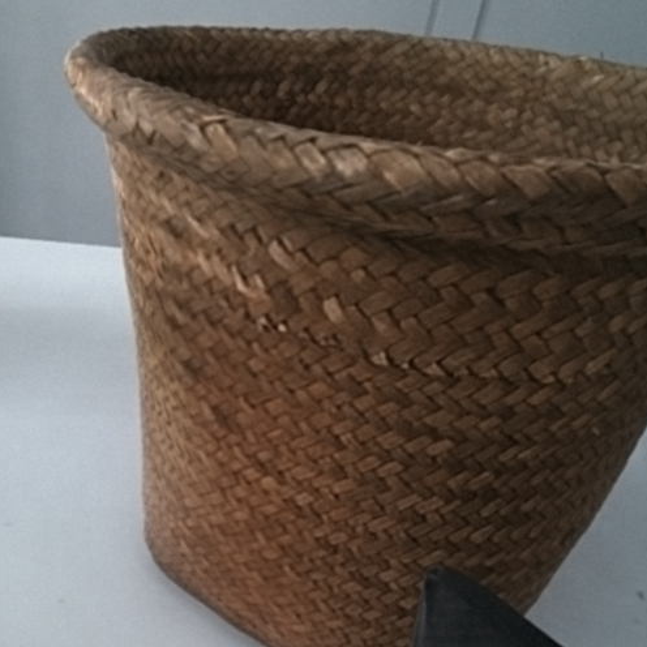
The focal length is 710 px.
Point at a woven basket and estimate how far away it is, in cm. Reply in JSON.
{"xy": [381, 322], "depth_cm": 18.9}
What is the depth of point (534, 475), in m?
0.220
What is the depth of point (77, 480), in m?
0.413
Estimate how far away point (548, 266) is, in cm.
17.0
